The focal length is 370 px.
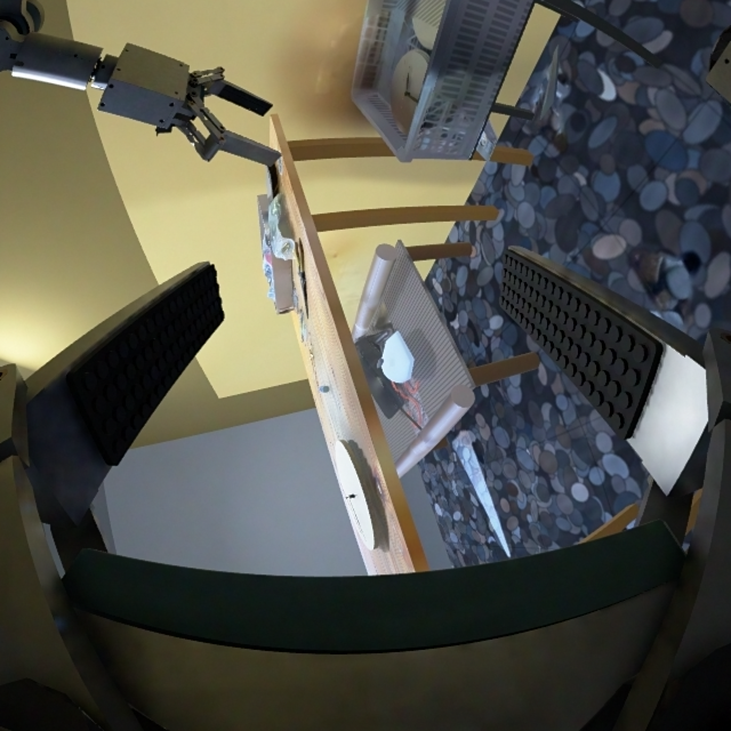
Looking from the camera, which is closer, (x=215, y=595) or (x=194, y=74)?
(x=215, y=595)

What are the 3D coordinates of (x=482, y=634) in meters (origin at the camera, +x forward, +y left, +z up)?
(0.016, -0.006, -0.015)

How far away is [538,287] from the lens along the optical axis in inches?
3.50

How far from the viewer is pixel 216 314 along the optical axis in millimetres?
112

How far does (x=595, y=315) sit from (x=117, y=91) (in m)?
0.391

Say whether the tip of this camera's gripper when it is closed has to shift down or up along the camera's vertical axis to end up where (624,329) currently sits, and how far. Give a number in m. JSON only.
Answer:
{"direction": "down", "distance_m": 0.028}

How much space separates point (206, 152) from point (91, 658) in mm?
395

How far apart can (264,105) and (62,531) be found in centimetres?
49.5

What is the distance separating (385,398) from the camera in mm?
1783

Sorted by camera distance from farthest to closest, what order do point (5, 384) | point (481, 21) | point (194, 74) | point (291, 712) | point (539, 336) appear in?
point (481, 21), point (194, 74), point (539, 336), point (5, 384), point (291, 712)

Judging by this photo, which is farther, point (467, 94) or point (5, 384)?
point (467, 94)

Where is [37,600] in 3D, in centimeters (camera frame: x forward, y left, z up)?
(1.1, 1.8, -1.3)

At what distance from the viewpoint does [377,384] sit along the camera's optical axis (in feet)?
5.892

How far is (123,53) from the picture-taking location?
0.207m

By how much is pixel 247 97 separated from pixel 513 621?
50.7cm

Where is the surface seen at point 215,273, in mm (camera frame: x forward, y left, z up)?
(108, 48, 29)

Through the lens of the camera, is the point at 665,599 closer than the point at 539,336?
Yes

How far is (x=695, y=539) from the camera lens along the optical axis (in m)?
0.016

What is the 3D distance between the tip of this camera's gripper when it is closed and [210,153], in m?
0.287

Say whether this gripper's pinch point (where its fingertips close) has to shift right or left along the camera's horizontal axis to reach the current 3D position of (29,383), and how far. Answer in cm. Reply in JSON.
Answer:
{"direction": "left", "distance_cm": 5.3}

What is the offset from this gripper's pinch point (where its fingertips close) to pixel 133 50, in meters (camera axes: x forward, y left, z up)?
(0.087, 0.231, 0.280)

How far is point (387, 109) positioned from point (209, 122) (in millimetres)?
722

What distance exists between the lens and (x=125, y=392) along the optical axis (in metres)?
0.061

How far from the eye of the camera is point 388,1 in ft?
1.930

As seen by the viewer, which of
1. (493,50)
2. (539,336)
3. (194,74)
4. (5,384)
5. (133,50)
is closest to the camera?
(5,384)

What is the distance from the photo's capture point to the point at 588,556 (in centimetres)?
1.9

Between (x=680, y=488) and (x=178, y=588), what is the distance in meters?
0.068
